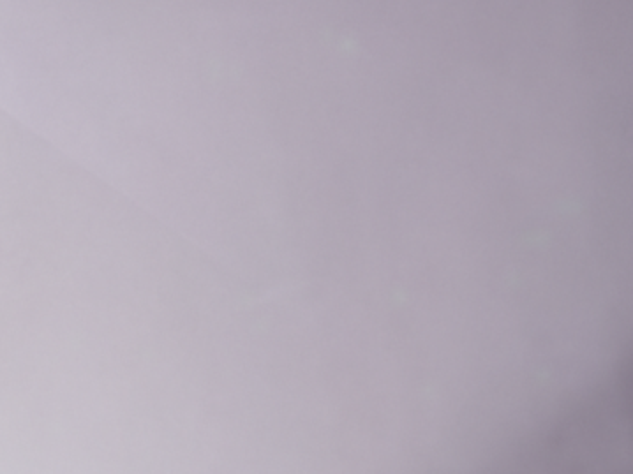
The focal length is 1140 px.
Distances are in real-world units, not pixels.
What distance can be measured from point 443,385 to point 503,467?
0.220 feet

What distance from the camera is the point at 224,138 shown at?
0.821m

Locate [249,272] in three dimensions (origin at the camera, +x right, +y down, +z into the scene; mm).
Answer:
(-47, 25, 802)

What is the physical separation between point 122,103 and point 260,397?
0.239 metres

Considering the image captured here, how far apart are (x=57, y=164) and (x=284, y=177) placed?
16.9 cm

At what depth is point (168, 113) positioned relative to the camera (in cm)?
82.9

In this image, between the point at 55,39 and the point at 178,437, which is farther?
the point at 55,39

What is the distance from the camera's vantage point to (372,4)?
0.829 metres

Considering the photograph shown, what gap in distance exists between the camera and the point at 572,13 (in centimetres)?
81.4

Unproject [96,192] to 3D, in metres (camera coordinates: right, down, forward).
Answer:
(-0.161, -0.032, 0.823)

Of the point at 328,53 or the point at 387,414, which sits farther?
the point at 328,53

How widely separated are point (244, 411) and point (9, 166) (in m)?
0.253

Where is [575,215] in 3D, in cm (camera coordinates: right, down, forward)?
(17.5, -1.4, 78.8)

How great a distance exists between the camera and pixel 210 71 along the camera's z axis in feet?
2.728

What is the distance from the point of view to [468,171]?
800 millimetres

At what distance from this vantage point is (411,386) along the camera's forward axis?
0.777m

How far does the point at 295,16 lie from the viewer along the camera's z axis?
2.732 ft

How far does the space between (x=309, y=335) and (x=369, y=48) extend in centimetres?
21.0

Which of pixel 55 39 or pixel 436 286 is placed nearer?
pixel 436 286

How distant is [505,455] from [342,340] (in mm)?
132

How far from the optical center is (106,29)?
845mm
